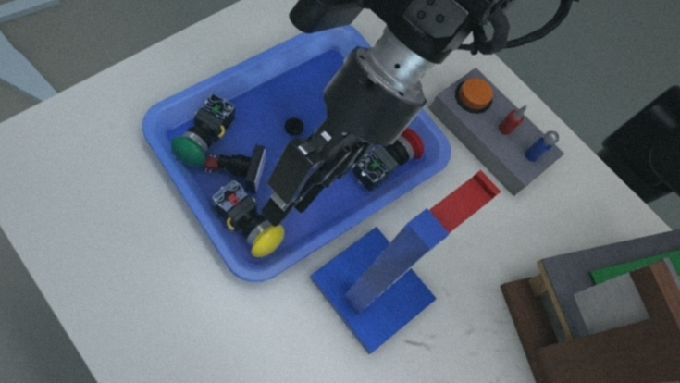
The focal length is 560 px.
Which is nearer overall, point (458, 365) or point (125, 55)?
point (458, 365)

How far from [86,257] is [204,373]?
0.544 feet

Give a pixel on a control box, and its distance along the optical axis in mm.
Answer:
[476,129], 652 mm

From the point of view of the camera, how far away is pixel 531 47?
67.87 inches

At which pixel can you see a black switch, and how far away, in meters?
(248, 169), 0.579 meters

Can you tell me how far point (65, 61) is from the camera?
4.661 ft

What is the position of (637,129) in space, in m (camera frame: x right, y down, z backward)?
(0.402, -0.084, -0.791)

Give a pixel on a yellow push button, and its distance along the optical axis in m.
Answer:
[257, 228], 0.548 m

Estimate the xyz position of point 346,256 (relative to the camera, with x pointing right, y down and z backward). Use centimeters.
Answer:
(0.6, 6.8, -58.1)

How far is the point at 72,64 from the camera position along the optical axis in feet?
4.664

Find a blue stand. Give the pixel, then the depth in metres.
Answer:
(369, 291), 0.493 metres

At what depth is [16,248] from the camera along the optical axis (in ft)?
1.749

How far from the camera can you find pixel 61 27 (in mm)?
1459

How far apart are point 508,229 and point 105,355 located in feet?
1.452

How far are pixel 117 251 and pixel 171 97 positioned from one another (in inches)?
6.91

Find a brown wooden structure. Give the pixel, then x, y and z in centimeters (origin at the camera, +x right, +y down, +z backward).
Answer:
(666, 330), at (22.9, 9.8, -41.4)

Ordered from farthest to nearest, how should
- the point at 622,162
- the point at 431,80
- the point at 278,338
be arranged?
the point at 622,162
the point at 431,80
the point at 278,338

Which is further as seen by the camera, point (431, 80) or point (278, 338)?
point (431, 80)

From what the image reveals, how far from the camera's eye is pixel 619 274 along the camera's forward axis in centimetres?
56.7

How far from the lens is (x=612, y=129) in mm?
1655

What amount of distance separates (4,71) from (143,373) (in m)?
1.170

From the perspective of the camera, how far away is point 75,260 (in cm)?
53.9

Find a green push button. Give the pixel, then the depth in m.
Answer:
(222, 115), 0.594 m
